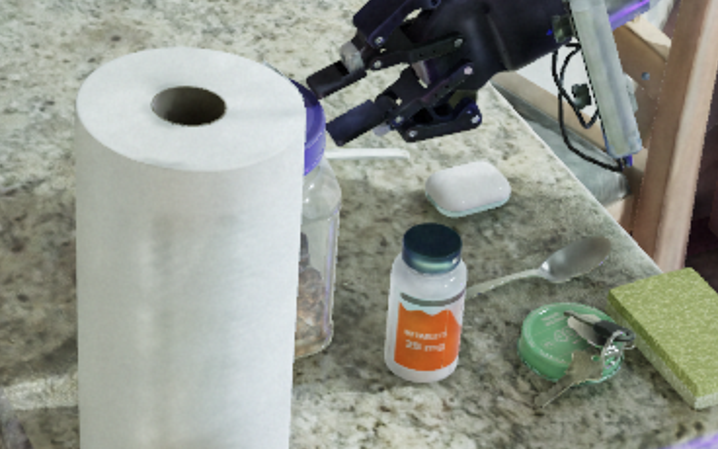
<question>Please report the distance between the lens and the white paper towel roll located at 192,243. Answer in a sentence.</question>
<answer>It's 1.36 metres away.</answer>
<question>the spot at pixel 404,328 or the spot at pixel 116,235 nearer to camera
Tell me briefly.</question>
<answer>Looks like the spot at pixel 116,235.</answer>
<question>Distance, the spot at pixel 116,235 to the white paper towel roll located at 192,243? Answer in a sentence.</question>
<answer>They're about 0.05 metres apart.</answer>
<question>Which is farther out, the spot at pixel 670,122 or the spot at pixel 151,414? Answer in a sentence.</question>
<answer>The spot at pixel 670,122, it's more distant.</answer>
